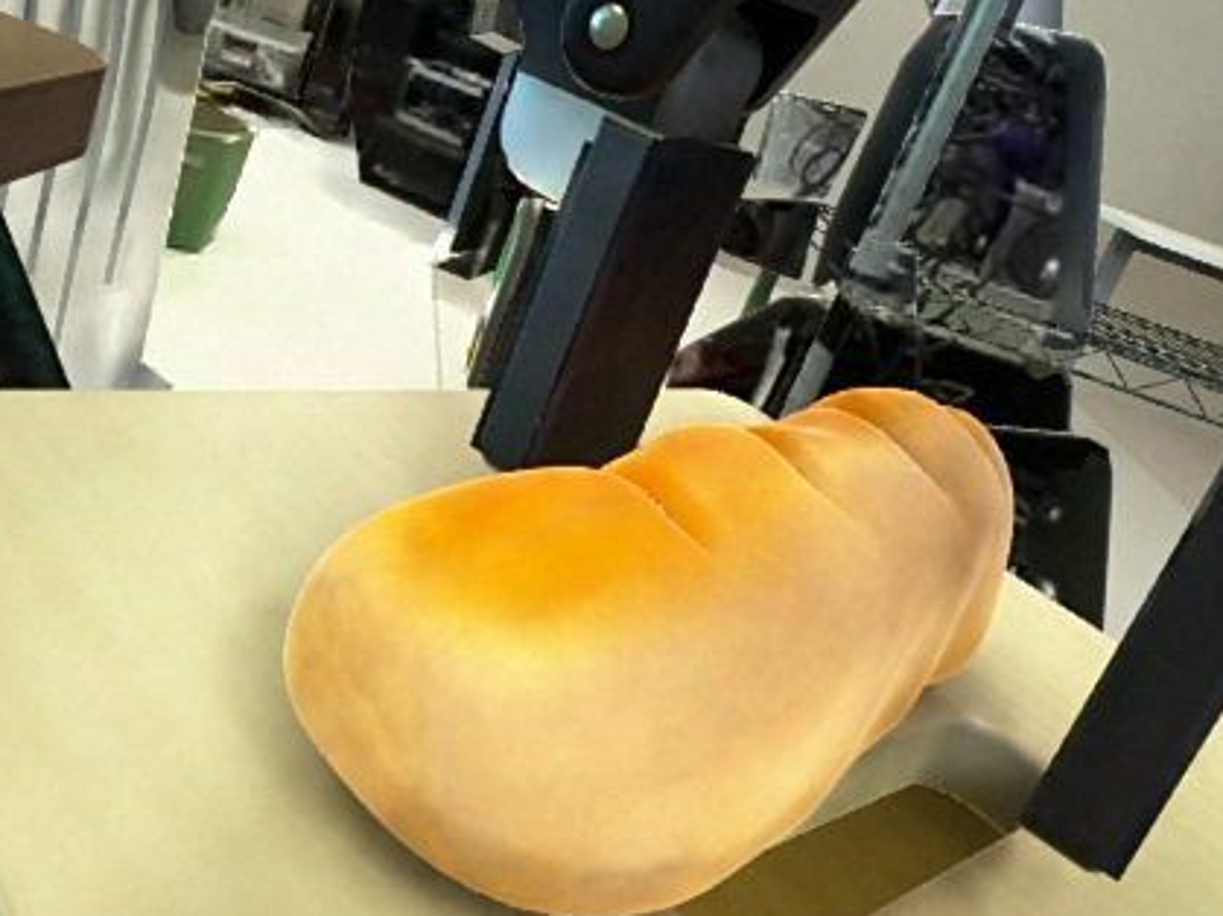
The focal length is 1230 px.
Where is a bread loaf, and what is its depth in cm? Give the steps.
Location: (865, 538)
Edges: (617, 461), (724, 877)
Span in pixels = √((724 - 617)² + (877 - 461)²) = 430 px
True span ≈ 3.2 cm
Depth = focal length × true span / span in pixels = 1230 × 3.2 / 430 = 9.2 cm
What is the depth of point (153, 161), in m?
0.561
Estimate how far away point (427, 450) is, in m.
0.145
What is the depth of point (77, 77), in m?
0.186
